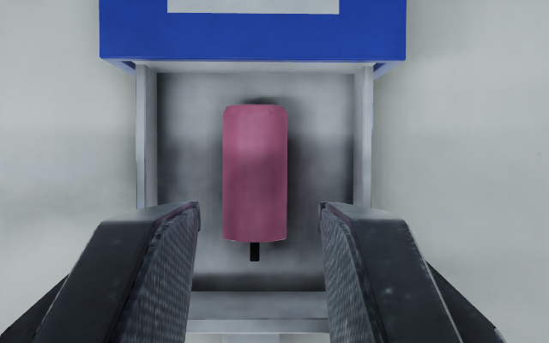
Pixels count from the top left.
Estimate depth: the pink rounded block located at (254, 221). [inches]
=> 4.0 in
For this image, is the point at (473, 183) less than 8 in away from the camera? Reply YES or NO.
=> YES
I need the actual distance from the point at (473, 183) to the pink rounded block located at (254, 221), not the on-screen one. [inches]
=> 2.2 in
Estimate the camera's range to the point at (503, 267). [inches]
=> 4.9 in
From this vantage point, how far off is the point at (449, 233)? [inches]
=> 4.9 in
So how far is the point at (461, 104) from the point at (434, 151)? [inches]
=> 0.5 in
